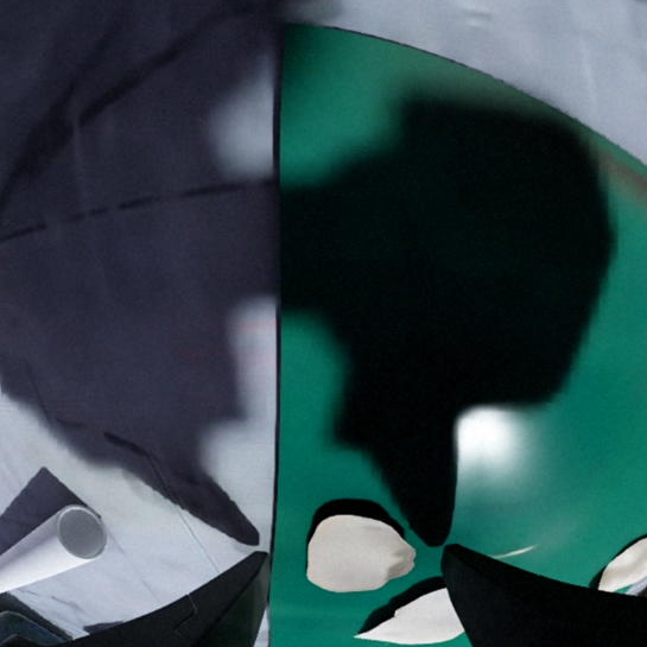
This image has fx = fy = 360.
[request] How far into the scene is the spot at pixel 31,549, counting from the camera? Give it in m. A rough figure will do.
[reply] approx. 0.09 metres
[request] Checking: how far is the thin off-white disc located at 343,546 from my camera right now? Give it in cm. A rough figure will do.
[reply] approx. 9 centimetres
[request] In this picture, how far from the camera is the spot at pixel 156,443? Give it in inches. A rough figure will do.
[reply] approx. 3 inches
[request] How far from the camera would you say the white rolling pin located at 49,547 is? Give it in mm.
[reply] approx. 81 millimetres
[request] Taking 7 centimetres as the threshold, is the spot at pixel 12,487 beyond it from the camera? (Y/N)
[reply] Y
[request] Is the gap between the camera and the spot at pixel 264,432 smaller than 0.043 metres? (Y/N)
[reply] N
